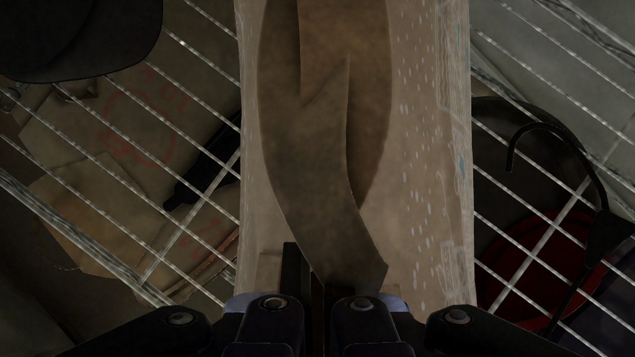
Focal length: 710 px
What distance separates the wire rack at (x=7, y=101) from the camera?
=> Approx. 0.868m.
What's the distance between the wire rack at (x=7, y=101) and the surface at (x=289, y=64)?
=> Approx. 0.819m.
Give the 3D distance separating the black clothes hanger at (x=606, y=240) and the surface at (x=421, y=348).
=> Approx. 0.458m.
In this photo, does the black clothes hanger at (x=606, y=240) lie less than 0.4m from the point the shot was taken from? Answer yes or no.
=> No.
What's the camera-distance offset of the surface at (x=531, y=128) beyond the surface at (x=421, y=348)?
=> Approx. 0.425m.
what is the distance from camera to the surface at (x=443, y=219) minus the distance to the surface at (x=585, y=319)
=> Approx. -0.356m.
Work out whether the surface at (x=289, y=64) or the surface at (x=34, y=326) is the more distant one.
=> The surface at (x=34, y=326).
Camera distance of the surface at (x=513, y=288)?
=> Approx. 0.559m.
